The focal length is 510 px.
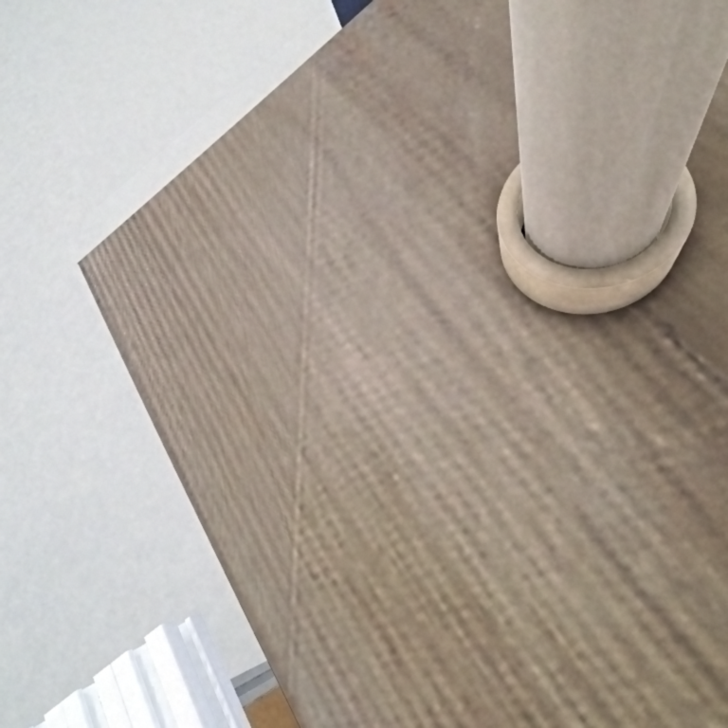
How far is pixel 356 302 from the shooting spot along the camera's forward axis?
0.471 ft

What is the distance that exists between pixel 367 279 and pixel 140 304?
0.079 metres

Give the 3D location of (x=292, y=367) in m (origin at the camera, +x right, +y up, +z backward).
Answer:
(-0.020, -0.001, -0.144)

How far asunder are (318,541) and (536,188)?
0.311 feet

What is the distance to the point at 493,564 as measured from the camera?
0.113 metres

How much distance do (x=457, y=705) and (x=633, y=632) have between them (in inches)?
1.56

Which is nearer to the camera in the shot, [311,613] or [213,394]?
[311,613]

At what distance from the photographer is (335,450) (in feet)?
0.435

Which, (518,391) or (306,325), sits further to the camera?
(306,325)

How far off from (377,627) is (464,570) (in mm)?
24

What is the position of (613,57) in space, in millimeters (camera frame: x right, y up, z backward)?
(30, 37, -61)

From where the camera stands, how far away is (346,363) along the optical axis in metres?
0.139

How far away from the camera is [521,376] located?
0.123m

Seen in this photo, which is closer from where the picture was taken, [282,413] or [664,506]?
[664,506]

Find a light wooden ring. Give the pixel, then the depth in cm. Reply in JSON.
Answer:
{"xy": [528, 274], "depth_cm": 11.6}

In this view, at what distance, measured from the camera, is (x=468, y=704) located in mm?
107

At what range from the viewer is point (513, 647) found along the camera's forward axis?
10.8 cm

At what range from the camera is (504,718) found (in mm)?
104
